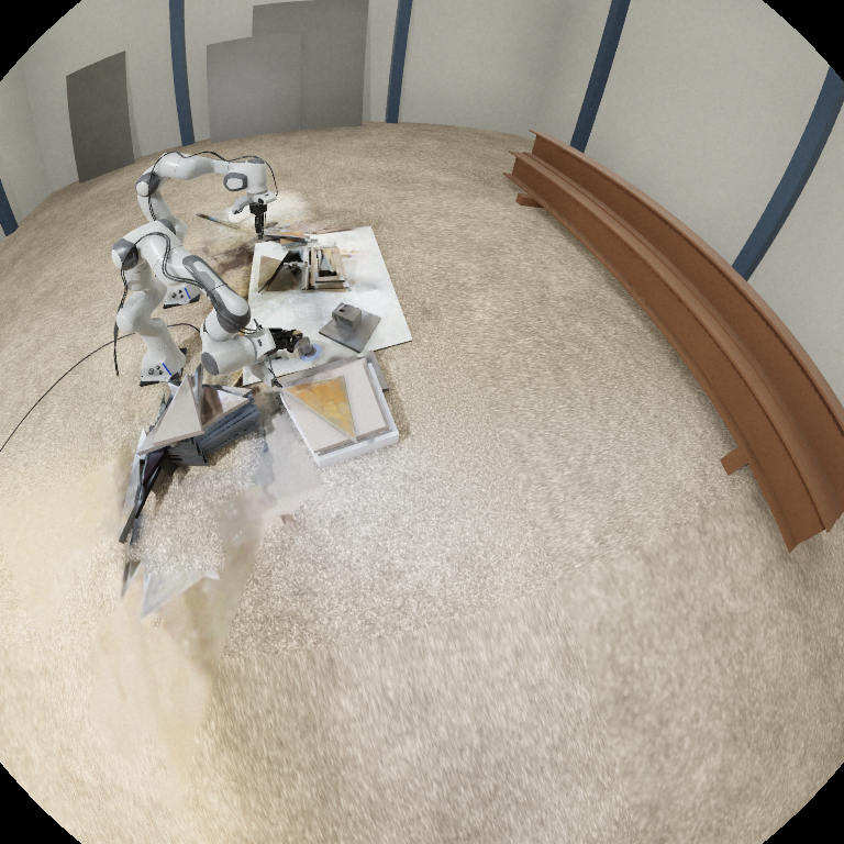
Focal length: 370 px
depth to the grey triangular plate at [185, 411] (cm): 97.5
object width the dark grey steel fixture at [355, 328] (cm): 18.6
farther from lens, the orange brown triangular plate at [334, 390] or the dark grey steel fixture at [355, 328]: dark grey steel fixture
